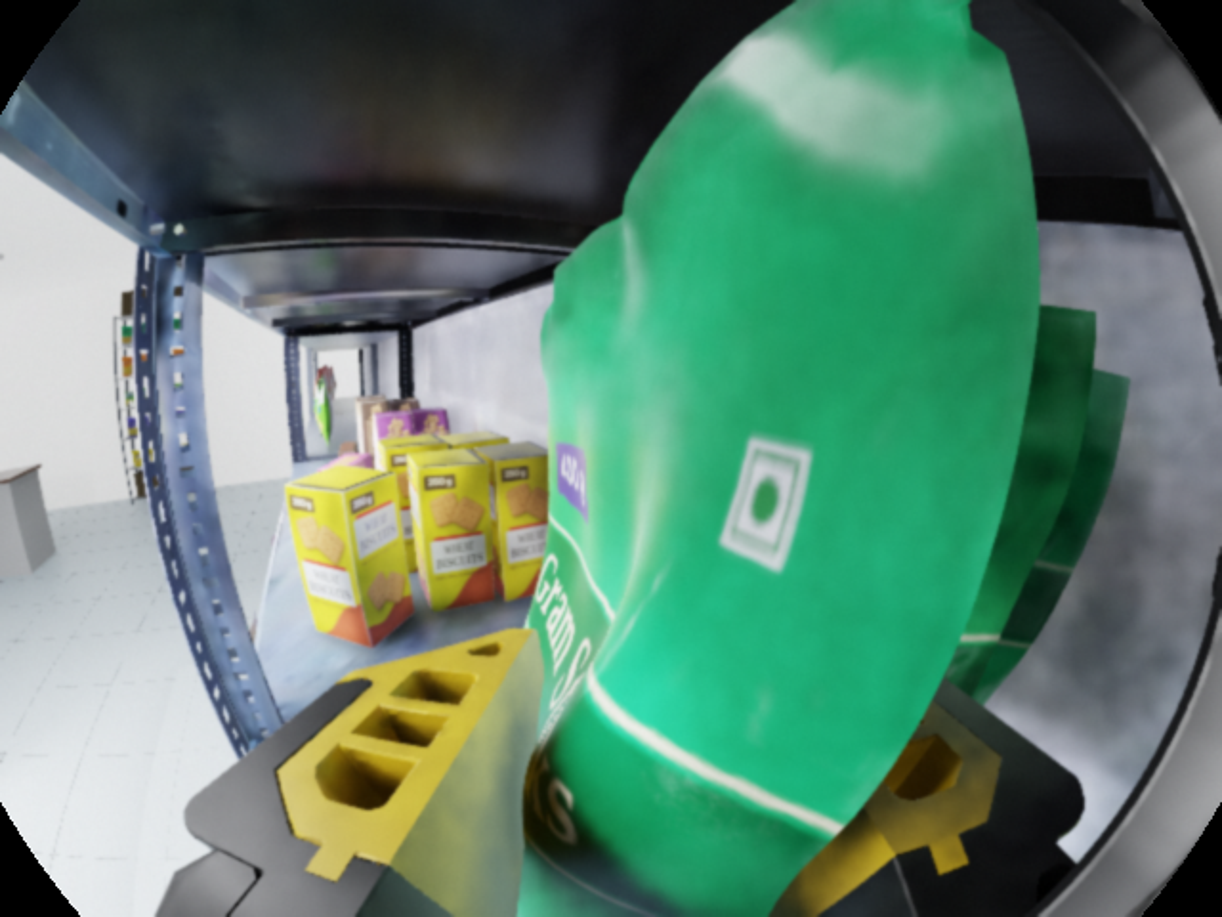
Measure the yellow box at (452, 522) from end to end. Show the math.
Real size: about 17.8 cm
Endpoints: (446, 450), (459, 607)
Size in the image = sqrt((459 - 446)^2 + (607 - 450)^2) = 158 px
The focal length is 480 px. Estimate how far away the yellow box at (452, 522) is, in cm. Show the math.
Depth = focal length * real size / size in the image = 480 * 17.8 / 158 = 54.1 cm
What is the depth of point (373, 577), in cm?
42.4
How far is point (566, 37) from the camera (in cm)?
10.8
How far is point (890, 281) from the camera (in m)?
0.027
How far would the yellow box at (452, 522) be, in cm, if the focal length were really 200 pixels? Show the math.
Depth = focal length * real size / size in the image = 200 * 17.8 / 158 = 22.5 cm
